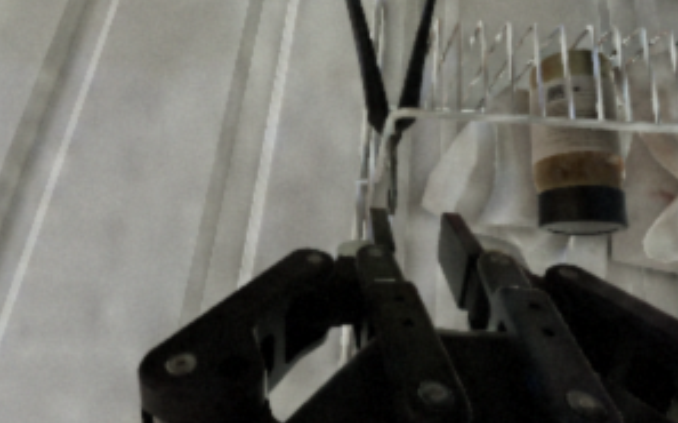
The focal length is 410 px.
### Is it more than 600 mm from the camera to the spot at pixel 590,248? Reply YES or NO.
NO

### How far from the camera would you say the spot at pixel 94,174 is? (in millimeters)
From the viewpoint of this photo, the spot at pixel 94,174 is 341 mm away.

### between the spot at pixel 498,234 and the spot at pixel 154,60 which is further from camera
Checking the spot at pixel 498,234 against the spot at pixel 154,60, the farther from the camera turns out to be the spot at pixel 154,60.

